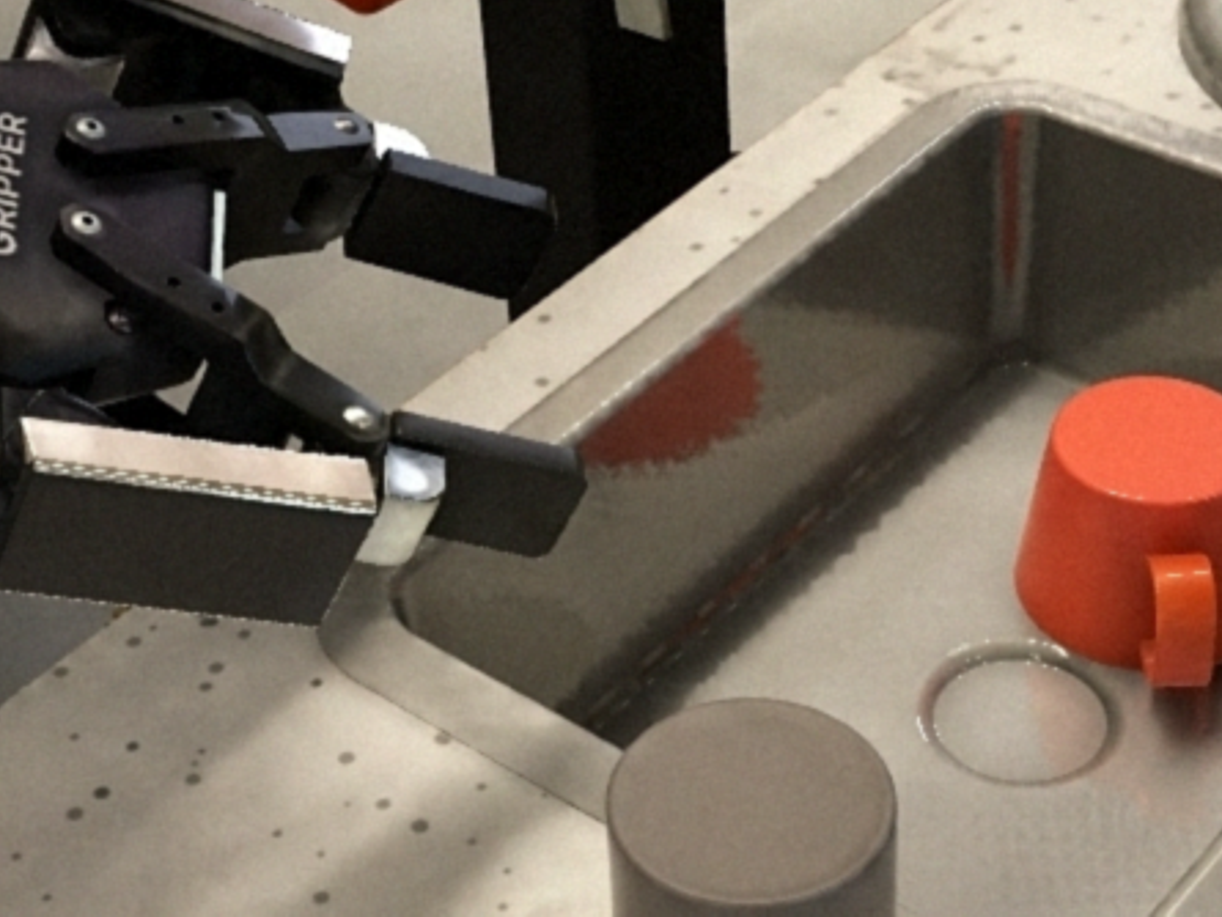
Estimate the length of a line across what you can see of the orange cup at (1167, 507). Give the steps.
Actual span ~ 6.5 cm
Edges: (1124, 669), (1200, 384)
Span in pixels = sqrt((1200 - 1124)**2 + (669 - 384)**2) = 295 px
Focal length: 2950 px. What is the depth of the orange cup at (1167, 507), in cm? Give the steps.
Depth = focal length * actual span / span in pixels = 2950 * 6.5 / 295 = 65.0 cm
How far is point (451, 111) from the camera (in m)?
1.777
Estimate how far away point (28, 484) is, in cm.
45.5
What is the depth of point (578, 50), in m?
0.958
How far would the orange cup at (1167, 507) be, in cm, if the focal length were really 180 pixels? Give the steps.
Depth = focal length * actual span / span in pixels = 180 * 6.5 / 295 = 4.0 cm
